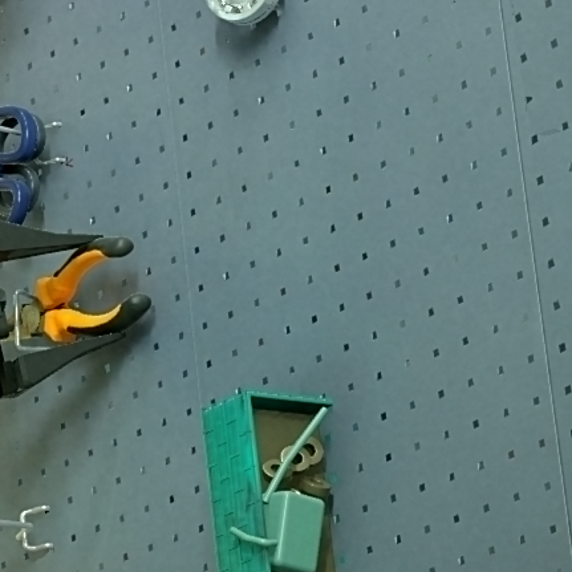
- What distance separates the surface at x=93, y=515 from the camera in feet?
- approx. 8.1 ft
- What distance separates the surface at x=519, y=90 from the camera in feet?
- approx. 7.3 ft
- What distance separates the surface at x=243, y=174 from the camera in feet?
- approx. 7.9 ft
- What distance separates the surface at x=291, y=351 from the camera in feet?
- approx. 7.7 ft
